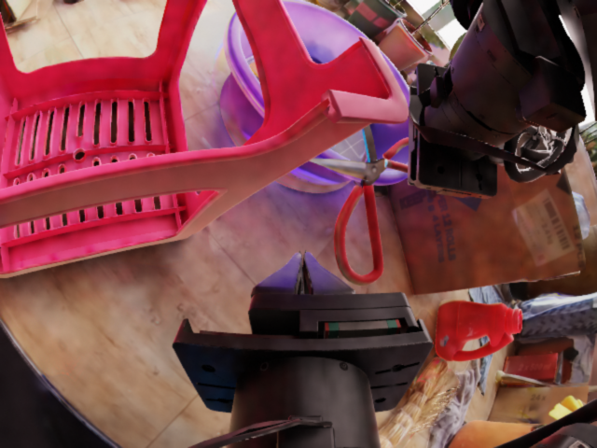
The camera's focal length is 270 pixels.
(1) How far into the scene is the red detergent jug located at column 468, row 317, counting from the camera? (in inches) Round it. Just the number.
Solution: 19
(2) Which one's nearer, the spot at pixel column 101, row 217 or the straw hand broom located at column 410, row 415?
Solution: spot at pixel column 101, row 217
(3) Can you estimate how far the red plastic stool located at column 354, row 79 is from the red detergent jug located at column 468, row 317? (in inches) Round it. Just the number.
Solution: 23
(4) From where the camera stands, is the red handled scissors located at column 369, row 173 or the spot at pixel column 265, row 37 closer?
Solution: spot at pixel column 265, row 37
(5) When you look at this photo, can you tell me which of the two, the red plastic stool located at column 354, row 79 or the spot at pixel column 129, row 416, is positioned farther away from the camera that took it?
Solution: spot at pixel column 129, row 416
